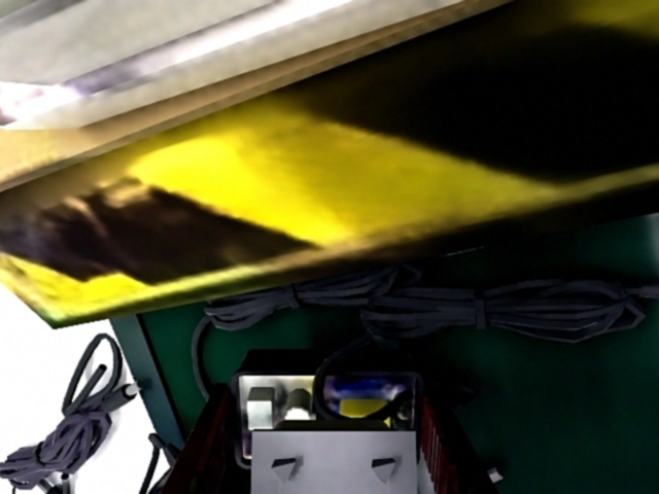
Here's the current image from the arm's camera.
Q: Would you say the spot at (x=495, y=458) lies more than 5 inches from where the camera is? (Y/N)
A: Y
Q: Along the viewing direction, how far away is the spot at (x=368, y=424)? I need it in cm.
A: Roughly 8.9 centimeters
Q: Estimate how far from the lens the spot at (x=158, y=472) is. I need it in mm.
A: Roughly 270 millimeters
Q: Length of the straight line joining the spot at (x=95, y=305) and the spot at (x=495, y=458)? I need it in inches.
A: Roughly 7.6 inches
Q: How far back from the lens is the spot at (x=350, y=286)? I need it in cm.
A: Roughly 19.0 centimeters
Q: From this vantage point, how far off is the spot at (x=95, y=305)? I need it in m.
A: Roughly 0.207 meters
